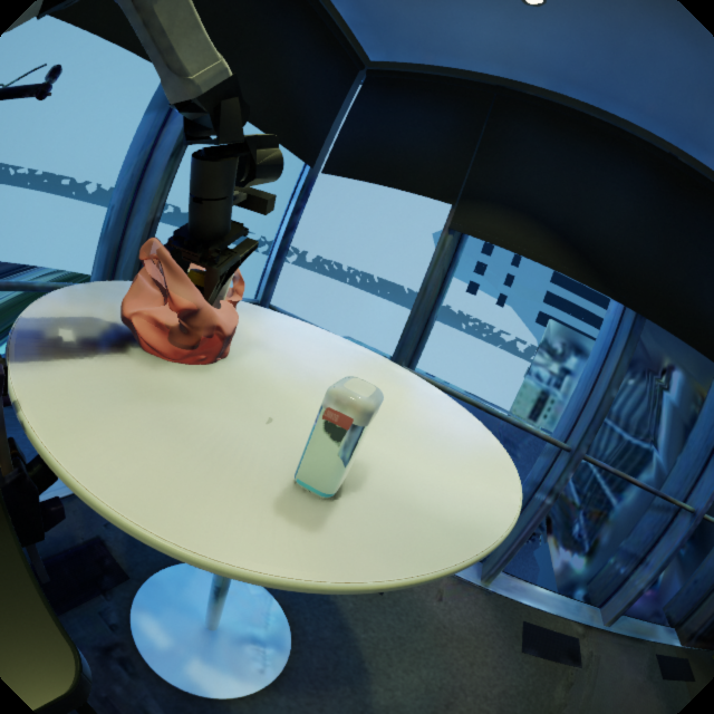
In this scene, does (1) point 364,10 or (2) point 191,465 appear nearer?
(2) point 191,465

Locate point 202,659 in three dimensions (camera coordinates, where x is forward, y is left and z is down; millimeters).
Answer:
(671, 506, 991)

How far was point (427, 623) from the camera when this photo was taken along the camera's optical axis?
1142 mm

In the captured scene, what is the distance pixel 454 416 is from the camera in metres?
0.670

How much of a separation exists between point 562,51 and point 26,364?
194.0 centimetres

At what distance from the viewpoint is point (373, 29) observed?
3.800 ft

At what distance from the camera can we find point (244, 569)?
0.161 meters

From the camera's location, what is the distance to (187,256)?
0.357m

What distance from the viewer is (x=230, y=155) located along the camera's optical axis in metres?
0.308

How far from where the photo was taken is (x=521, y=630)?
1144 millimetres

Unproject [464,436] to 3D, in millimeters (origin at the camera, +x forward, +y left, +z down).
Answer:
(567, -195, 145)

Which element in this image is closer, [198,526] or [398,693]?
[198,526]

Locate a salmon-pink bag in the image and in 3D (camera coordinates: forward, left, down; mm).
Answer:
[176, 322], at (357, 217, -41)

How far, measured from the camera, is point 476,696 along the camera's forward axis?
0.759m

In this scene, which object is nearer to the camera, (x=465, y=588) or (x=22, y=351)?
(x=22, y=351)

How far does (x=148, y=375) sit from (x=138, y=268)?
39.98 inches

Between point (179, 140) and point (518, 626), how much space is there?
2691 mm

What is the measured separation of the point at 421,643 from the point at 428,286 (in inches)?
64.14
